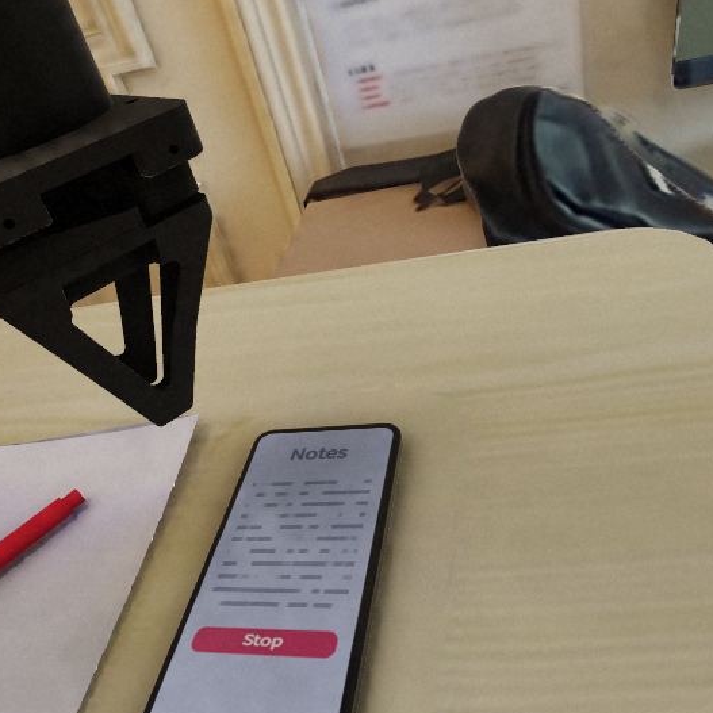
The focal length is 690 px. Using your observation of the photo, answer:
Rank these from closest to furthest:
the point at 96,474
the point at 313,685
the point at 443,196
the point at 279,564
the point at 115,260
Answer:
the point at 115,260, the point at 313,685, the point at 279,564, the point at 96,474, the point at 443,196

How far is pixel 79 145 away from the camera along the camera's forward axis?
0.548 ft

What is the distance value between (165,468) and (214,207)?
71.3cm

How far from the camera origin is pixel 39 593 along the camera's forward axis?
0.971 ft

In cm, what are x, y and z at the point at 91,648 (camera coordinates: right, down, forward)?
(-10.4, 11.4, 26.6)

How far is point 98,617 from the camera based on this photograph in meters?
0.277

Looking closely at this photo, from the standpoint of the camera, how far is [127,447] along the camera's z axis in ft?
1.183

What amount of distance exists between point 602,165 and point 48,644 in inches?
22.85

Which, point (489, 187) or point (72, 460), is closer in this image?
point (72, 460)

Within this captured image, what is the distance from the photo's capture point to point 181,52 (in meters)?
0.857

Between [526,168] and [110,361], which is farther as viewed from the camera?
[526,168]

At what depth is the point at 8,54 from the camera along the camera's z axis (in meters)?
0.169

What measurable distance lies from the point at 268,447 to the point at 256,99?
665 millimetres

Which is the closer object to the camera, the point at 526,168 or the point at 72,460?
the point at 72,460

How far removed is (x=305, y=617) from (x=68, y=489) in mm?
165

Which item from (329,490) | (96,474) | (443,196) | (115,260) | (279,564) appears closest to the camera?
(115,260)

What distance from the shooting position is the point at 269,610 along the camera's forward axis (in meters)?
0.253

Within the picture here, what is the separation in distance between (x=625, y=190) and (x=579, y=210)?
0.193ft

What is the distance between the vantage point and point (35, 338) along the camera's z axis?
18.9cm

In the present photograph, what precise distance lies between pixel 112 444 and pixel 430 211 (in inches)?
16.96

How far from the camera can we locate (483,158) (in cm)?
64.3

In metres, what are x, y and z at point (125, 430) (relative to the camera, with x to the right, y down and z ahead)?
(-0.126, 0.041, 0.373)

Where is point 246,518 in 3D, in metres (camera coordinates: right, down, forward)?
(-0.047, 0.070, 0.293)
